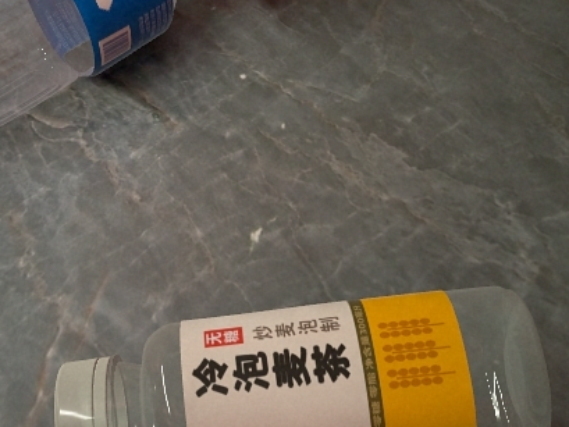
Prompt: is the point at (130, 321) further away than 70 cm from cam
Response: No.

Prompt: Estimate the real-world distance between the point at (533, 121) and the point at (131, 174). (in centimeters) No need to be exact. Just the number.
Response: 18

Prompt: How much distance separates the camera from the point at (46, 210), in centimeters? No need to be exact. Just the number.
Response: 40

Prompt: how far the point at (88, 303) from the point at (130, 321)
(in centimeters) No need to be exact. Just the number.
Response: 2

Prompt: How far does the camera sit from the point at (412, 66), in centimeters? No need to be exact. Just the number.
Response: 44

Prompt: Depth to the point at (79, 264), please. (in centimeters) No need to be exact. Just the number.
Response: 38

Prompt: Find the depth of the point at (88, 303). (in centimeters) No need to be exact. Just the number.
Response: 36

